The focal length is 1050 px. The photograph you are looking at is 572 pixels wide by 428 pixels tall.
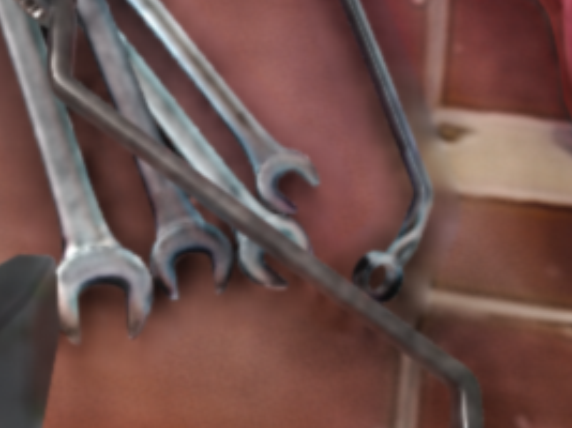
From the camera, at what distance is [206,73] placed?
326 millimetres

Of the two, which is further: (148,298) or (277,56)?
(277,56)

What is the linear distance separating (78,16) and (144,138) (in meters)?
0.05

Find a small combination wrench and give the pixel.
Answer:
(260, 144)

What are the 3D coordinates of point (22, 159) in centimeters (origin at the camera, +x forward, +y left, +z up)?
(31.8, 8.1, 1.7)

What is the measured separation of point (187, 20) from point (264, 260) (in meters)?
0.08

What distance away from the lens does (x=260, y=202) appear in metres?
0.32

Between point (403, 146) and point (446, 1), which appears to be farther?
point (446, 1)

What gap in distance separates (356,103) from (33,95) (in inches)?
3.96

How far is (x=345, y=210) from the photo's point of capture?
32.4 cm

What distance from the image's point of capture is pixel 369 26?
0.33 meters

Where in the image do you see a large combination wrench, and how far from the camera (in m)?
(63, 157), 0.313 m

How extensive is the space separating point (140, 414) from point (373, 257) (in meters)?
0.08

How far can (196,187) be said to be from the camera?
30.0 cm

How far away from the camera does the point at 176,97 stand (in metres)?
0.33

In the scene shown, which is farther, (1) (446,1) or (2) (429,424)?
(1) (446,1)

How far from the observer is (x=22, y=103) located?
0.32 m

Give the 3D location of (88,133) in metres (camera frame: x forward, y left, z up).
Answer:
(0.322, 0.061, 0.025)

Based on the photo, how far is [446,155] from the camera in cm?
33.2
